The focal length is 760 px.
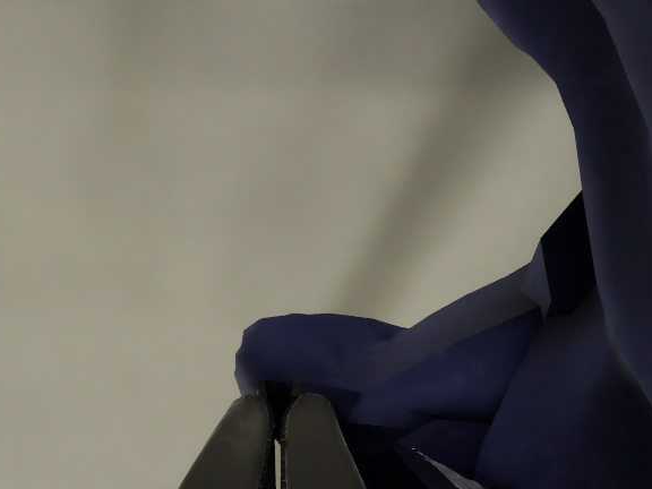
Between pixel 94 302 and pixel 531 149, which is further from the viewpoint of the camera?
pixel 94 302

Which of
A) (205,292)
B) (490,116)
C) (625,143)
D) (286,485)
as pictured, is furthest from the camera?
(205,292)

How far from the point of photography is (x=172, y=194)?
7.84 inches

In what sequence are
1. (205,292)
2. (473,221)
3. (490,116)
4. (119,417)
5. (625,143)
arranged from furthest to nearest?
(119,417)
(205,292)
(473,221)
(490,116)
(625,143)

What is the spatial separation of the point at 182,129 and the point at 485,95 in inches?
2.79

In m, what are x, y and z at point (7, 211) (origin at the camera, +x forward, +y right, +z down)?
(0.213, -0.090, -0.009)

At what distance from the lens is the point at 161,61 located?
170 mm

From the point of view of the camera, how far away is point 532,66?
0.159m

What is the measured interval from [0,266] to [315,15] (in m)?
0.135

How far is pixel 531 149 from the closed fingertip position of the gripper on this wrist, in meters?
0.107

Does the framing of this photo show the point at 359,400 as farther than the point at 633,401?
Yes

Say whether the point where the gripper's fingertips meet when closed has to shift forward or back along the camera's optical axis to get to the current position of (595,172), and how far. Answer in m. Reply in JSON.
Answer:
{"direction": "back", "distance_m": 0.041}

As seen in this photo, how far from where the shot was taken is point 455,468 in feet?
0.251

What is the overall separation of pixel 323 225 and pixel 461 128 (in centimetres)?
4.6

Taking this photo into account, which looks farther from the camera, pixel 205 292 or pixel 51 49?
pixel 205 292

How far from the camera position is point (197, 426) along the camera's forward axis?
11.21 inches

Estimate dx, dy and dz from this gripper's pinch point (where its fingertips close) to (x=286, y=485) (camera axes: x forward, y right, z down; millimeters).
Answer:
(-24, 2, -1)

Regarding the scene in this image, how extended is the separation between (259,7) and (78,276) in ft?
0.368

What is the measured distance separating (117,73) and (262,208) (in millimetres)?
50

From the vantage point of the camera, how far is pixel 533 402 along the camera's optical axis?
0.076m

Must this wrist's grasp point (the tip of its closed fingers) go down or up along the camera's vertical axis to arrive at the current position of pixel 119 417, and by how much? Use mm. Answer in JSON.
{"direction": "down", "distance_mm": 44}

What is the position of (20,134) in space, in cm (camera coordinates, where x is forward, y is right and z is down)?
(19.1, -7.8, -2.8)

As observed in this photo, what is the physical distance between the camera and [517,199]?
7.26 inches

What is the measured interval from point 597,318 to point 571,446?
1.4cm

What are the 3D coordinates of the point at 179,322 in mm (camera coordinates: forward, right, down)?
(239, -46, 24)

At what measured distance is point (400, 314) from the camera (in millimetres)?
221

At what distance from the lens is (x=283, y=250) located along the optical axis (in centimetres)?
20.9
